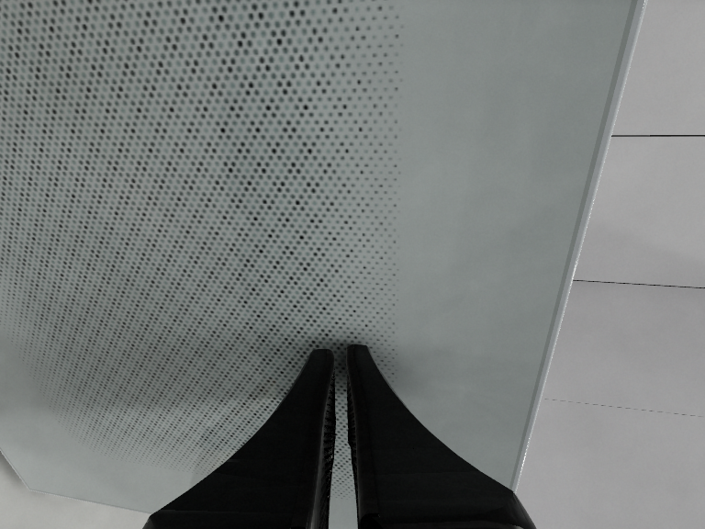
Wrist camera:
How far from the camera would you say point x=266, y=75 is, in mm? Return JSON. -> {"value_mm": 87}
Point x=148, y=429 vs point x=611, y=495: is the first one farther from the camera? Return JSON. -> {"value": false}
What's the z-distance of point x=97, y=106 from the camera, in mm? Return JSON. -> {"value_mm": 98}
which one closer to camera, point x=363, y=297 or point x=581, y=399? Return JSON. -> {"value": "point x=363, y=297"}
